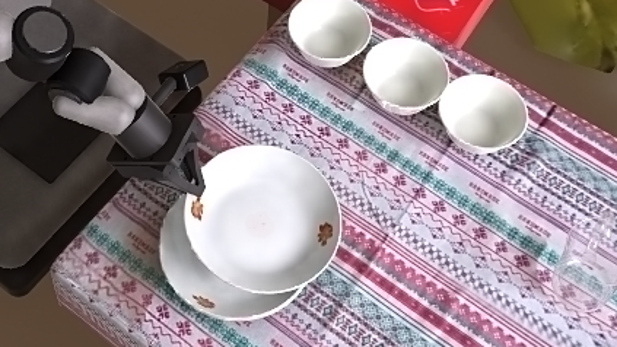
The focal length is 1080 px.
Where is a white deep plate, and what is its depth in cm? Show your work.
Location: (283, 203)
Endpoints: (183, 218), (340, 218)
Size in pixels = 340 − 183 = 157 px
Actual size ≈ 17.7 cm
Depth = focal length × actual size ÷ size in pixels = 1080 × 17.7 ÷ 157 = 121.8 cm
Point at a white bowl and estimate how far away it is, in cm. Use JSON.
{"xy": [312, 28], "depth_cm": 144.0}
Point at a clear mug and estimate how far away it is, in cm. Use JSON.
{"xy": [585, 252], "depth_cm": 123.3}
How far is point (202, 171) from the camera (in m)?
1.228
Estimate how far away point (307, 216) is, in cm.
124.0
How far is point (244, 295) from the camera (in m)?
1.225
